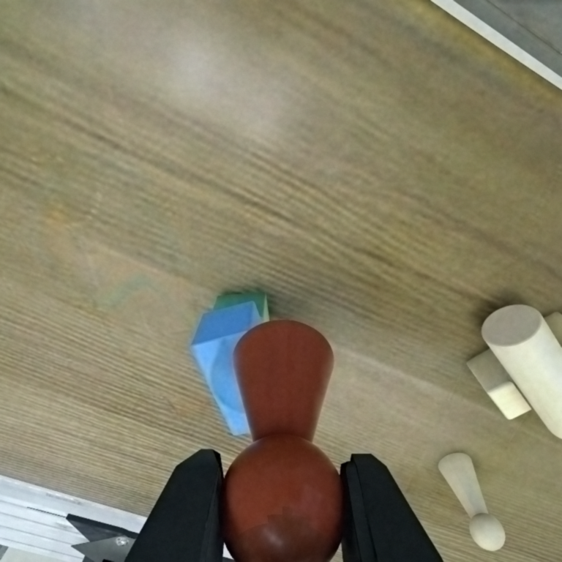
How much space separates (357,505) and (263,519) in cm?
2.2

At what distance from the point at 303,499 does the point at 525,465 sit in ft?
0.959

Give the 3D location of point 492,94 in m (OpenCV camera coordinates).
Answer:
(0.099, -0.087, 0.170)

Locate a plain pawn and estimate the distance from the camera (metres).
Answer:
(482, 522), 0.234 metres

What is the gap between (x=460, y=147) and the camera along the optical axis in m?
0.180

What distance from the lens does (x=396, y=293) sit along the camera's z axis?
0.216 m

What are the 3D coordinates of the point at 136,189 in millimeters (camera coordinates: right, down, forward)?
(-76, -48, 190)

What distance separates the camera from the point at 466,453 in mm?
277

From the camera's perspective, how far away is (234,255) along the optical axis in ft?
0.677

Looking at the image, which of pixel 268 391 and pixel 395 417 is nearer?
pixel 268 391

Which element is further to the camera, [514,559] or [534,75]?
[514,559]

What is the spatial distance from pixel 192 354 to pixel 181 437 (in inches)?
3.10

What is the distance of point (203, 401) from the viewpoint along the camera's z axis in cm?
25.5

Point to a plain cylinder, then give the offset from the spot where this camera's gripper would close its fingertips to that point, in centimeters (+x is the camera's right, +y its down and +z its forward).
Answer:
[526,349], offset (12.2, -2.0, 7.8)

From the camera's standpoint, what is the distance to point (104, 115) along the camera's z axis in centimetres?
17.5

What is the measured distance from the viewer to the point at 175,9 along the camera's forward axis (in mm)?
156

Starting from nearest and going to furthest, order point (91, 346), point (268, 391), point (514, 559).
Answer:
point (268, 391) → point (91, 346) → point (514, 559)

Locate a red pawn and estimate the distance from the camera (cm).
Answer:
(287, 359), 12.0 cm

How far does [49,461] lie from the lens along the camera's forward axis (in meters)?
0.283

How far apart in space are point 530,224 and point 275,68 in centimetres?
15.6
